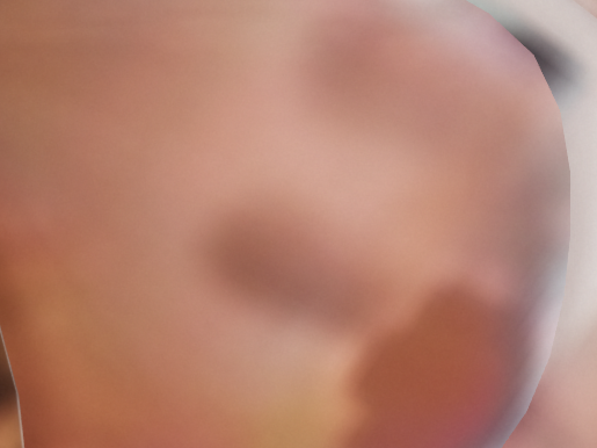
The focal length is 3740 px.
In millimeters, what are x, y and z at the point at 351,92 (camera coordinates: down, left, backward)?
(-17, -7, -470)

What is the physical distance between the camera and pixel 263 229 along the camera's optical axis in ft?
1.519

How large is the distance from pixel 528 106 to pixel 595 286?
0.025m

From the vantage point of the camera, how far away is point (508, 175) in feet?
1.538

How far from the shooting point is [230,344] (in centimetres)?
45.5

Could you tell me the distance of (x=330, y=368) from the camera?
17.93 inches

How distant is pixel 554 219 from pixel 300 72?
0.121 ft

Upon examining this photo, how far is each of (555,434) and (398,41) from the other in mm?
53

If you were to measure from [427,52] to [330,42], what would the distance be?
0.040 ft

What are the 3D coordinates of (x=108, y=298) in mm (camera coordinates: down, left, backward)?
(9, 23, -456)

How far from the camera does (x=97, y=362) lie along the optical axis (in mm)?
452

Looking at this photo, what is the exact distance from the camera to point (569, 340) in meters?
0.475

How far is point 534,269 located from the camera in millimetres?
466

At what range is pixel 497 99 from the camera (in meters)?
0.472

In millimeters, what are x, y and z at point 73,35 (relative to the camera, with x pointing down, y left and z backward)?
(-24, 28, -472)

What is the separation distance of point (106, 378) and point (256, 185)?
1.30 inches

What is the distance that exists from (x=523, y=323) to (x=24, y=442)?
0.064 metres

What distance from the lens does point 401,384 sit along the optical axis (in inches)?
17.96
